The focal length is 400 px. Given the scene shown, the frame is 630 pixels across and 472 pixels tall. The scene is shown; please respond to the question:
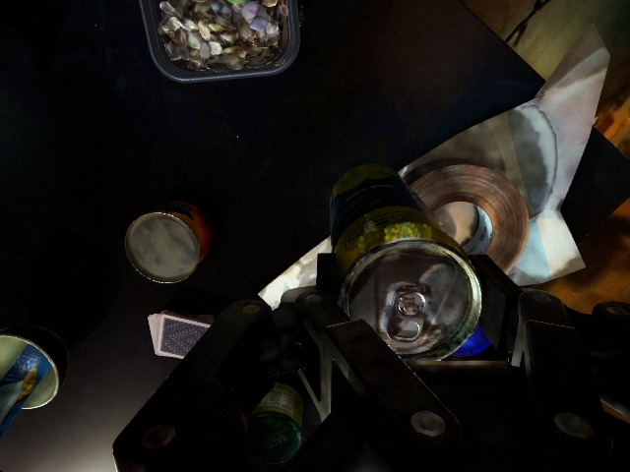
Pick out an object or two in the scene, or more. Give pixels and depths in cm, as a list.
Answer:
- cylindrical container (198, 217): 47.4 cm
- crumpled paper (509, 141): 44.9 cm

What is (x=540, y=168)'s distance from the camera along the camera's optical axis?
454mm

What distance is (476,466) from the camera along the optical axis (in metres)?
0.070

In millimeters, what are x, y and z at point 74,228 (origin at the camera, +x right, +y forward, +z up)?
(-308, 517, 9)

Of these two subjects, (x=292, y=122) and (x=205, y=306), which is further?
(x=205, y=306)

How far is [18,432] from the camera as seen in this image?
0.637 m

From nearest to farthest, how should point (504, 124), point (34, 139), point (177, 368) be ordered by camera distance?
1. point (177, 368)
2. point (504, 124)
3. point (34, 139)

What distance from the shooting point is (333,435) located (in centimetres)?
7.8

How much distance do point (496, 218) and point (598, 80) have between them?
0.559 feet

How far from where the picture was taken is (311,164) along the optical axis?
1.558 ft

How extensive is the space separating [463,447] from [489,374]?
0.026 meters

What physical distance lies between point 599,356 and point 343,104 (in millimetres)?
384

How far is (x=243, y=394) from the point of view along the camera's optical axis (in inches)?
4.58

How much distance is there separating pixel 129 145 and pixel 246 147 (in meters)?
0.140

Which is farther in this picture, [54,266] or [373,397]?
[54,266]

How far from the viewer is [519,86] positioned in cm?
43.6

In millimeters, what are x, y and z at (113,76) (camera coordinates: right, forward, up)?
(-226, 453, 180)

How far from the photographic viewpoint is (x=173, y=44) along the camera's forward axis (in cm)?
38.9
